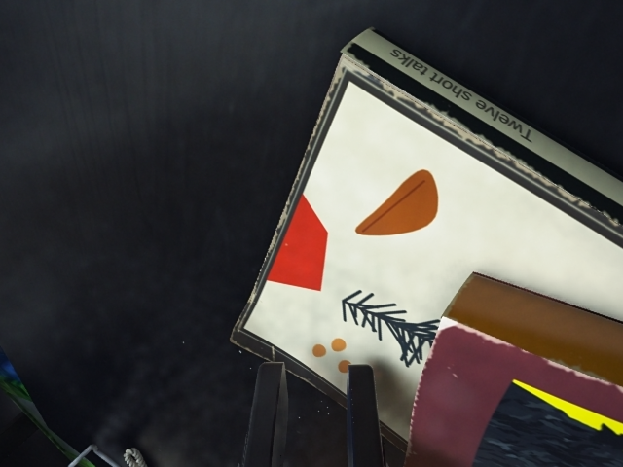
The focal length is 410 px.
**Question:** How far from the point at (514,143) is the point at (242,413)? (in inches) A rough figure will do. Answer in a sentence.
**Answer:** A string stretched from the point at (242,413) to the point at (514,143) would measure 8 in.

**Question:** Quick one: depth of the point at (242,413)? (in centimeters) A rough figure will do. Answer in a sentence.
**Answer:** In this image, the depth of the point at (242,413) is roughly 23 cm.

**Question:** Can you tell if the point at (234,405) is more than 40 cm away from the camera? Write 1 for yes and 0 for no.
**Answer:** 0

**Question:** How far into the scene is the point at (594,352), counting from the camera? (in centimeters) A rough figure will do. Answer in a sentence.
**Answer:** The camera sees the point at (594,352) at a depth of 7 cm.

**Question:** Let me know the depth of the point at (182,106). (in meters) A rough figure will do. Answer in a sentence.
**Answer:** Seen from the camera, the point at (182,106) lies at a depth of 0.13 m.

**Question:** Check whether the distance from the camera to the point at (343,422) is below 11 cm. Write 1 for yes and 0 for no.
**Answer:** 0

